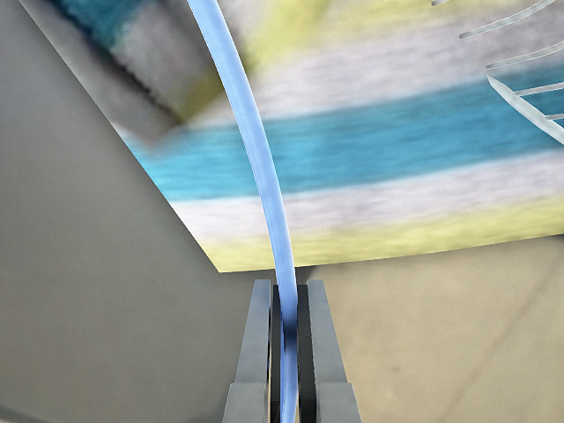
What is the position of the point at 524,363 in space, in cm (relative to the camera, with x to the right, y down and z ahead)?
(8.6, 5.4, 20.5)

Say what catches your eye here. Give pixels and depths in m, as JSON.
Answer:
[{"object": "white wire fan cage", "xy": [511, 100], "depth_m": 0.157}]

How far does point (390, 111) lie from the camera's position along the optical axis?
0.518 feet

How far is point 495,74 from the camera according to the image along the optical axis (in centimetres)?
15.5

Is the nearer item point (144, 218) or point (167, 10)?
point (167, 10)

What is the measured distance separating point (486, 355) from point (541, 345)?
1.9 cm

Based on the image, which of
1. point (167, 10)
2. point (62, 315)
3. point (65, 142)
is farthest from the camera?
point (62, 315)

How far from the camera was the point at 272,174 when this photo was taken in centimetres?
12.9

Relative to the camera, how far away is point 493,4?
0.147 metres

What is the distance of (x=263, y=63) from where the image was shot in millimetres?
156

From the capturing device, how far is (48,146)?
0.573ft

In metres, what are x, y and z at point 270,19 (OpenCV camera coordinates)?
(-0.003, -0.050, 0.151)

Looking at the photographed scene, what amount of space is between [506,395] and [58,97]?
0.182 meters

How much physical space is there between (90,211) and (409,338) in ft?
0.377

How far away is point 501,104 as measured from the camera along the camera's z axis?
15.9cm

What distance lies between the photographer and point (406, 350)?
0.667 feet

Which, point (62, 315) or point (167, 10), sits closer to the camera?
point (167, 10)

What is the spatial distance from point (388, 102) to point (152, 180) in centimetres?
7.2
